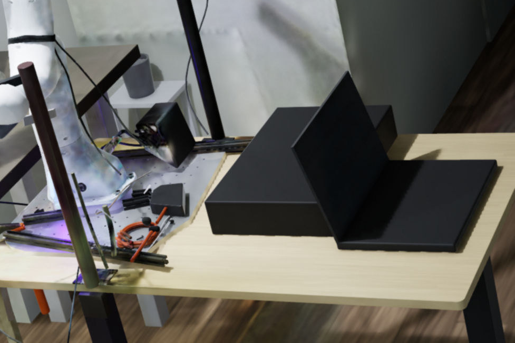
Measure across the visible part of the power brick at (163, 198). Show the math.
Physical size: about 8.1 cm
Edges: (150, 198), (185, 200)
Apparent size = sqrt((185 - 150)^2 + (200 - 198)^2) = 35 px
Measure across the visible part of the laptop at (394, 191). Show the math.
Physical size: about 39.7 cm
Edges: (300, 134), (464, 233)
Apparent size = sqrt((464 - 300)^2 + (233 - 134)^2) = 192 px
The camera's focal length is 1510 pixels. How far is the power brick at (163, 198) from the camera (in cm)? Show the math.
Distance = focal length * physical size / apparent size = 1510 * 8.1 / 35 = 349.5 cm
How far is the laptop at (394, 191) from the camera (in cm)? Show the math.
Distance = focal length * physical size / apparent size = 1510 * 39.7 / 192 = 312.2 cm
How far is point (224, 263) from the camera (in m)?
3.270
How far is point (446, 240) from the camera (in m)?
3.101
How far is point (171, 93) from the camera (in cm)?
494.5
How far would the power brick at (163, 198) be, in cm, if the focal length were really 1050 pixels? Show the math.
Distance = focal length * physical size / apparent size = 1050 * 8.1 / 35 = 243.0 cm
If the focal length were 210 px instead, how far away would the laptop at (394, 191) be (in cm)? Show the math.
Distance = focal length * physical size / apparent size = 210 * 39.7 / 192 = 43.4 cm
